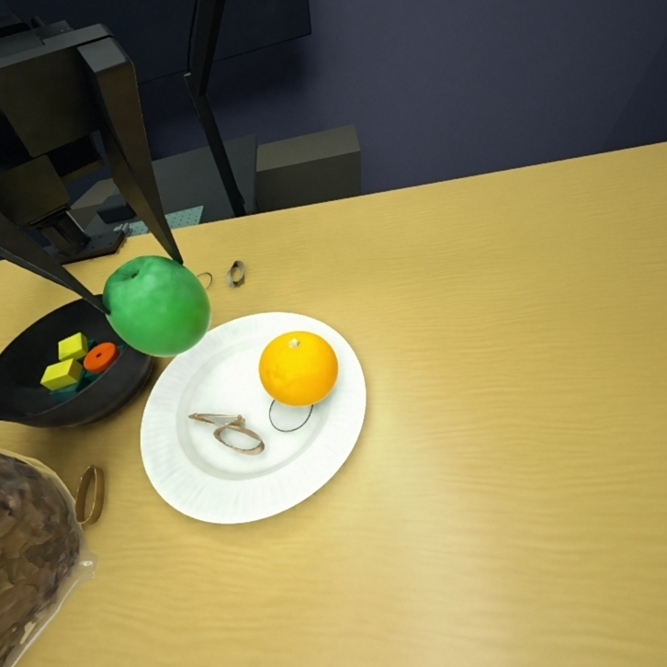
(1) Figure out whether the orange fruit or the yellow block at pixel (62, 370) is nearer the camera.
Solution: orange fruit
(2) Width of the orange fruit please. Measure in inches.
Solution: 3
